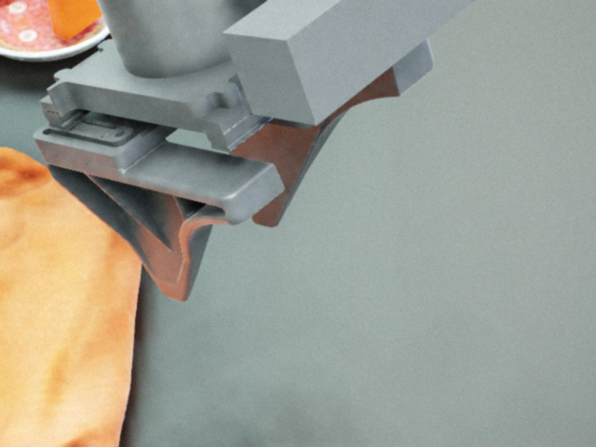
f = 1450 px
What's the depth to pixel <308, 37>? Roughly is fine.
Answer:
37 centimeters
Which sits closer to the camera, pixel <128, 205> or pixel <54, 20>, in this frame?
Answer:
pixel <128, 205>
Depth of pixel <522, 101> from the viewer? Roughly is fine.
Answer:
70 centimeters
Estimate the distance between the camera and pixel <242, 310>. Roughly is fine.
Answer:
62 centimeters
Depth reading at pixel <535, 152>? Roughly is fine.
Answer:
68 centimeters
Estimate the distance that separates pixel <308, 37> and pixel <54, 20>. Roughly is fine.
Answer:
37 centimeters
Compute the depth of pixel <455, 33> in camera coordinates. Roughly is fine.
Answer:
74 centimeters
